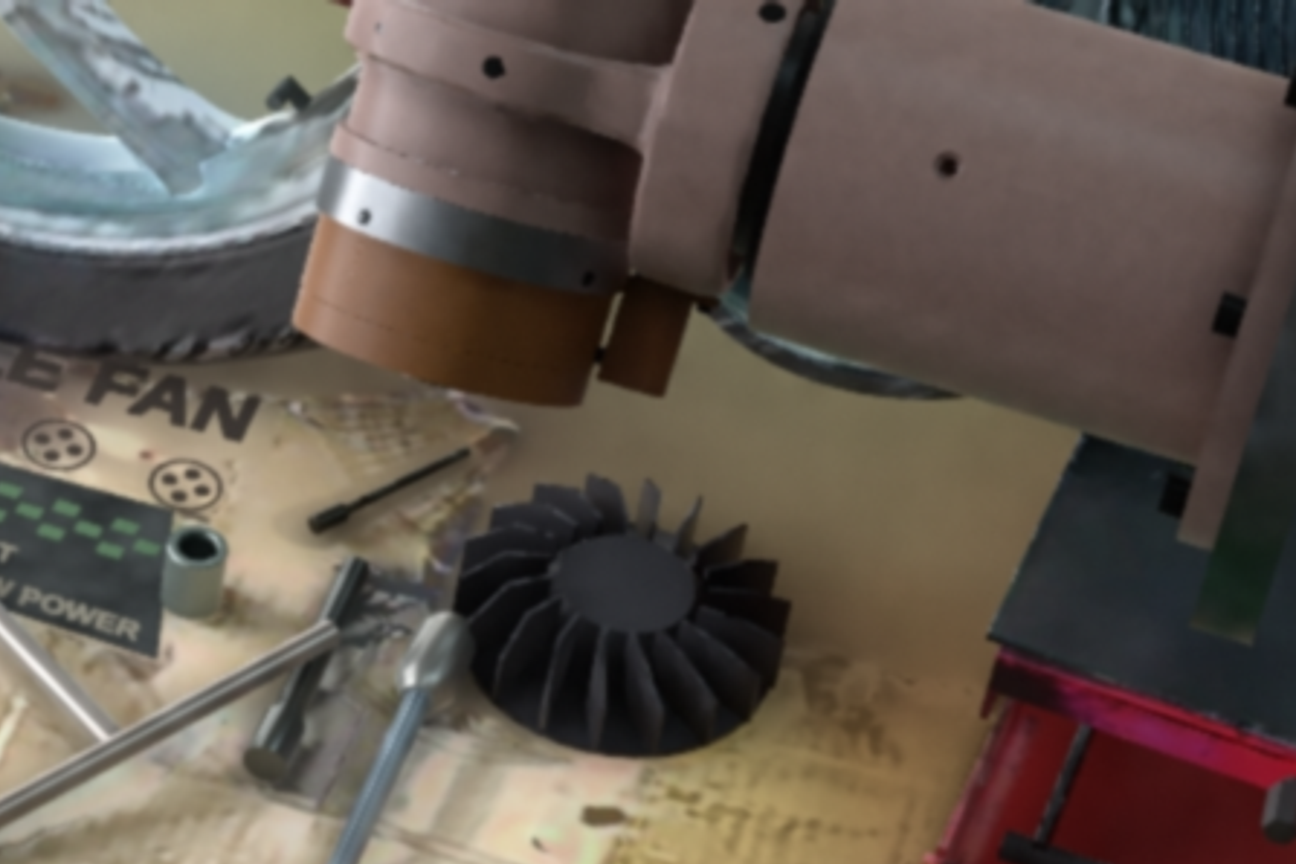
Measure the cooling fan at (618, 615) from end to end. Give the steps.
Physical size ≈ 12.5 cm
Endpoints: (458, 584), (785, 649)
Size in pixels = √((785 − 458)² + (649 − 584)²) = 333 px
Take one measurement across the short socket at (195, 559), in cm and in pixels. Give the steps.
Physical size ≈ 3.6 cm
Endpoints: (187, 619), (201, 525)
Size in pixels = √((201 − 187)² + (619 − 525)²) = 95 px
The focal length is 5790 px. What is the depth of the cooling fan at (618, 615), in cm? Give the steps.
Distance = focal length × physical size ÷ size in pixels = 5790 × 12.5 ÷ 333 = 217.3 cm
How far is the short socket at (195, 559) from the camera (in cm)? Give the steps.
Distance = focal length × physical size ÷ size in pixels = 5790 × 3.6 ÷ 95 = 219.4 cm
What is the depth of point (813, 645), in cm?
221.0
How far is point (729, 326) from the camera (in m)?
2.065
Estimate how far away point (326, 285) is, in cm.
138.2
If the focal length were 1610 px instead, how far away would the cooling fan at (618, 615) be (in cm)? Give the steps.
Distance = focal length × physical size ÷ size in pixels = 1610 × 12.5 ÷ 333 = 60.4 cm
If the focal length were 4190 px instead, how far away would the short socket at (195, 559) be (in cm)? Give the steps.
Distance = focal length × physical size ÷ size in pixels = 4190 × 3.6 ÷ 95 = 158.8 cm
